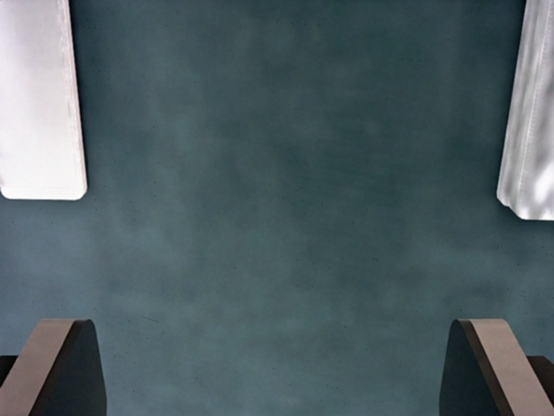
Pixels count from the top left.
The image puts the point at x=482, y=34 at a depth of 8.0 inches.
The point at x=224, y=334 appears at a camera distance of 9.6 inches.
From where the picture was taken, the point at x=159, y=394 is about 10.1 inches away.
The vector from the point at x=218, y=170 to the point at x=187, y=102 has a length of 1.0 inches.
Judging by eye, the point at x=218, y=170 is 8.7 inches from the camera.
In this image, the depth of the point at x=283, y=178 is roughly 8.7 inches.
